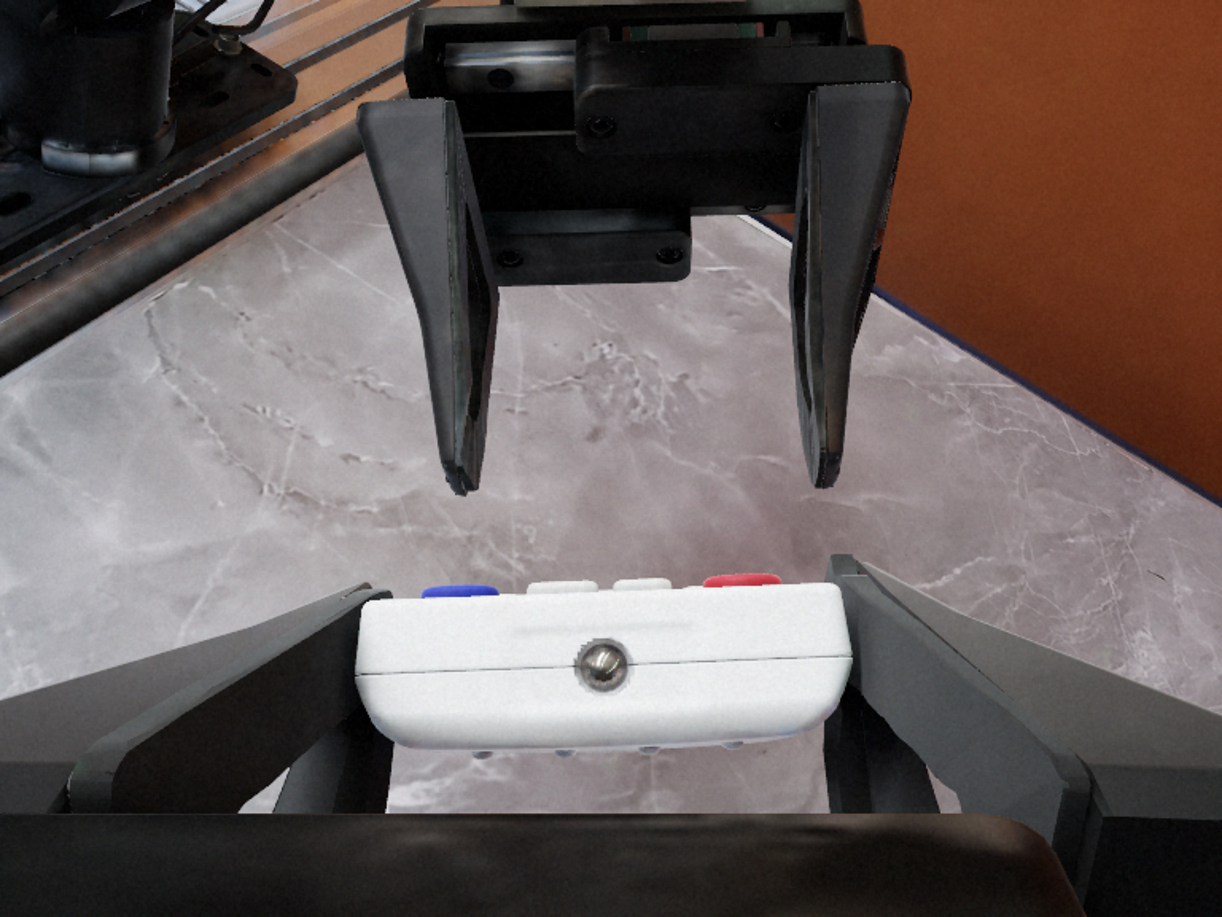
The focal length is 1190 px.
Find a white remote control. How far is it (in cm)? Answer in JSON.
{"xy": [425, 650], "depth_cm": 11.5}
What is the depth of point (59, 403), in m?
0.42
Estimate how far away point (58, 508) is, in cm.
39.3
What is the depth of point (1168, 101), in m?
0.59
